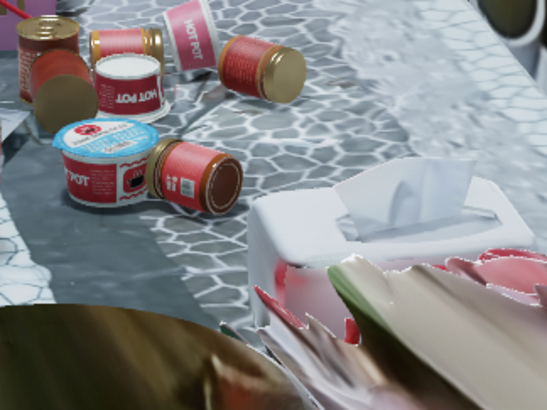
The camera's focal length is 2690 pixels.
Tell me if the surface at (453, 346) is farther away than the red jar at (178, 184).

No

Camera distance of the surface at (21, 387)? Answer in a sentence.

Measured from the camera, the surface at (21, 387) is 1.77 m away.

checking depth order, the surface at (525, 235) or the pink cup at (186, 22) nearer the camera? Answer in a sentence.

Of the surface at (525, 235) and the pink cup at (186, 22), nearest the camera position is the surface at (525, 235).

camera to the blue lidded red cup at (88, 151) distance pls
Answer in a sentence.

The blue lidded red cup at (88, 151) has a depth from the camera of 2.08 m.

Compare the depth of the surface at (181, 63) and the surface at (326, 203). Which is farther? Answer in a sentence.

Of the surface at (181, 63) and the surface at (326, 203), the one sitting further away is the surface at (181, 63).

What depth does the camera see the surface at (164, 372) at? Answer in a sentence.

The camera is separated from the surface at (164, 372) by 1.75 m.

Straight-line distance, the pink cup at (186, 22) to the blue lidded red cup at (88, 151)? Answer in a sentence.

Measured point to point, the pink cup at (186, 22) and the blue lidded red cup at (88, 151) are 0.29 m apart.

